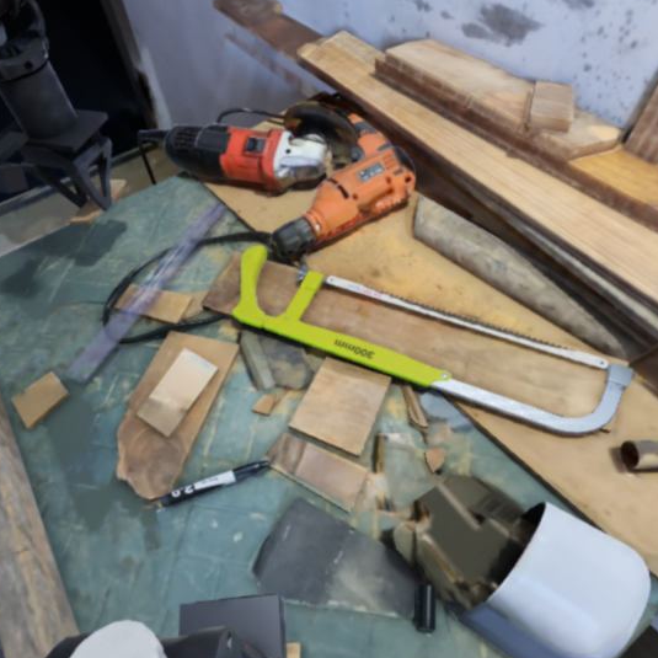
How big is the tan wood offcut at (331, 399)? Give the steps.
Actual size ~ 7.8 cm
Edges: (308, 389), (374, 418)
Apparent size = sqrt((374 - 308)**2 + (418 - 389)**2) = 72 px
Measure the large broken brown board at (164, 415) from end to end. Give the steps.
Actual size ~ 19.1 cm
Edges: (130, 486), (203, 337)
Apparent size = sqrt((203 - 130)**2 + (486 - 337)**2) = 166 px
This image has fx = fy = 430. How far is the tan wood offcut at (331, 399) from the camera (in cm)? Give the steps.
Distance = focal length * actual size / apparent size = 430 * 7.8 / 72 = 46.6 cm
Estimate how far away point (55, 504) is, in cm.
43.7
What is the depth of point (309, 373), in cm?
48.4
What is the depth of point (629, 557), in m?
0.30
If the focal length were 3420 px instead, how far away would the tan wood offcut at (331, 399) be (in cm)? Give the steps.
Distance = focal length * actual size / apparent size = 3420 * 7.8 / 72 = 370.5 cm
